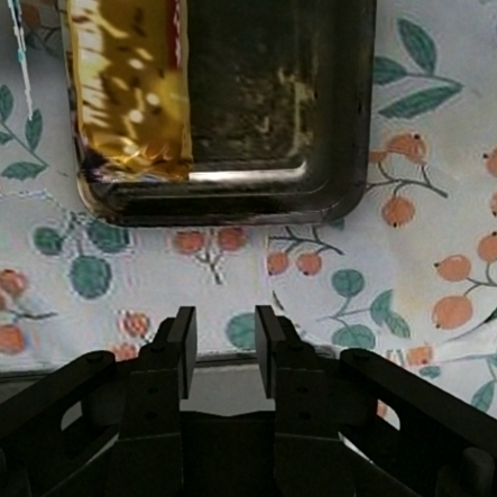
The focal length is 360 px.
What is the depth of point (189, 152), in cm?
22.4
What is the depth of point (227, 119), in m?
0.238
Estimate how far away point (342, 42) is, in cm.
21.7
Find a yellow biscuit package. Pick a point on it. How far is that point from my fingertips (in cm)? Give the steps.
Where the fingertips would meet: pixel (226, 333), depth ≈ 15.1 cm
Yellow biscuit package: pixel (131, 82), depth ≈ 18.3 cm
Forward = object depth - fingertip depth = 18.3 - 15.1 = 3.2 cm
Right of the fingertips ≈ -4.7 cm
Down from the fingertips ≈ -12.2 cm
Straight-line distance = √(forward² + right² + down²) = √(3.2² + (-4.7)² + (-12.2)²) = 13.5 cm
